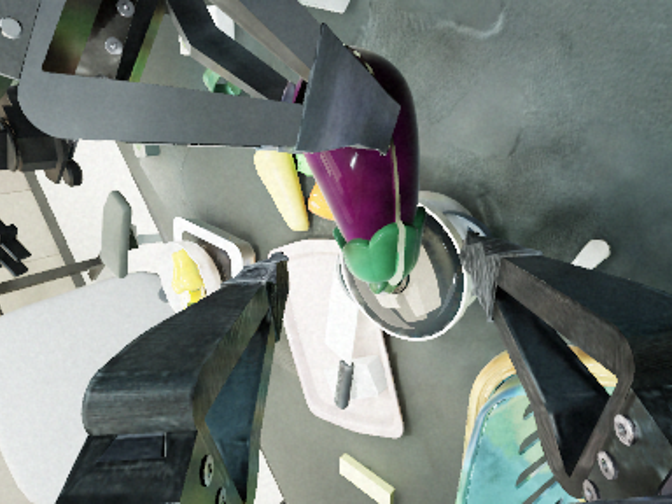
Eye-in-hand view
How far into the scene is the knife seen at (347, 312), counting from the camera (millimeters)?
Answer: 435
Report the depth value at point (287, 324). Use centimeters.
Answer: 52.5
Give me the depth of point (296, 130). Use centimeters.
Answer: 10.0
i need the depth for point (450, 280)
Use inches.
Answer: 11.6
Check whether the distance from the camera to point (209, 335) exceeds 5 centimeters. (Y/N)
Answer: Y
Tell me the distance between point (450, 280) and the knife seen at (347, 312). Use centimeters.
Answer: 16.0
